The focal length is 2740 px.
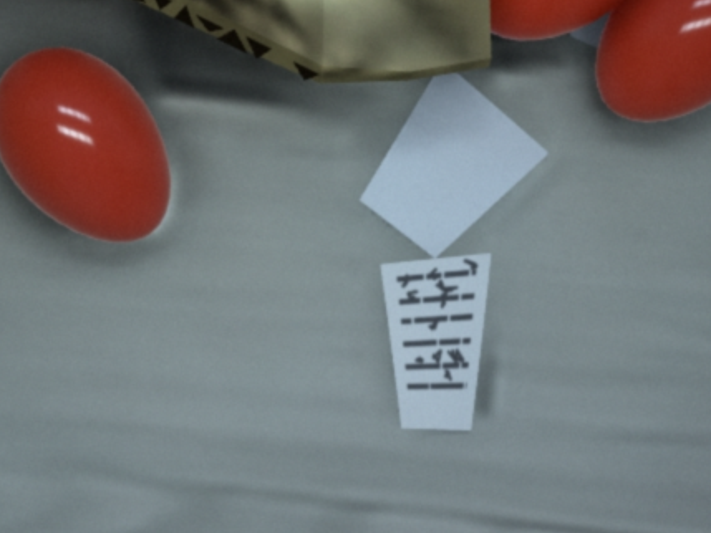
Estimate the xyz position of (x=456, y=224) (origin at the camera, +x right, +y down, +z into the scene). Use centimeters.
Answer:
(1.9, -0.8, 52.5)

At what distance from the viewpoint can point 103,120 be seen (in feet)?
1.62

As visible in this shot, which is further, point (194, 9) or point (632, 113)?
point (632, 113)

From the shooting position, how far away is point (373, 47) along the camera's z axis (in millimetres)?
493

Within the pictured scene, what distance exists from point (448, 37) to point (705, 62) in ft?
0.16

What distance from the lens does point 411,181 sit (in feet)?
1.72

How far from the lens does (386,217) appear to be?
1.718 feet

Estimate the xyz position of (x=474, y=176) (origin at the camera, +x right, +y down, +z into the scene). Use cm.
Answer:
(2.3, -1.7, 52.6)

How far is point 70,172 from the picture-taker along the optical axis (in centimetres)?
49.4

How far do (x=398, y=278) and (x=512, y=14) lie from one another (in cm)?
5.5

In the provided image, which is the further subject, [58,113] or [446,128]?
[446,128]

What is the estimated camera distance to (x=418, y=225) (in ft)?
1.72

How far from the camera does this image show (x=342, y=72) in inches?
19.28

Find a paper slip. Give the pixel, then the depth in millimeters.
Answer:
[446, 134], 526 millimeters

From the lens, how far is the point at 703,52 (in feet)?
1.67

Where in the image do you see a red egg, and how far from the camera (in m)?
(93,149), 0.493 m

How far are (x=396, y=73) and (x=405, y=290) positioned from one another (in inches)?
1.96

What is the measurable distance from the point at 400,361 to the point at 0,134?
88mm
